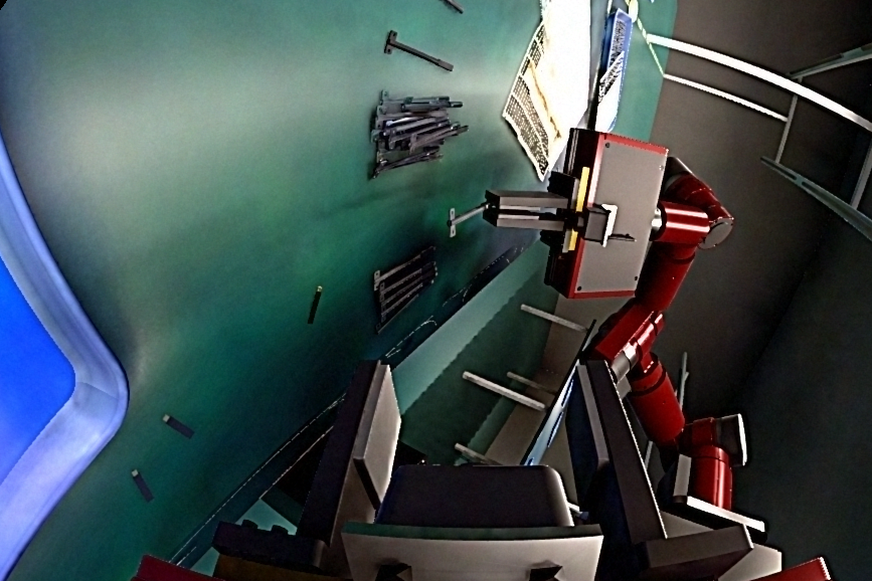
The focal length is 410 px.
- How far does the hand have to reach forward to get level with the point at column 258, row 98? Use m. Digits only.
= 0.119
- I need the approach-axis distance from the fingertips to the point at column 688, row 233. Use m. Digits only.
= 0.276
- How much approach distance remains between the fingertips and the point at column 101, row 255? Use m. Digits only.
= 0.027
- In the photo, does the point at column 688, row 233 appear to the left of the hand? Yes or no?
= No.
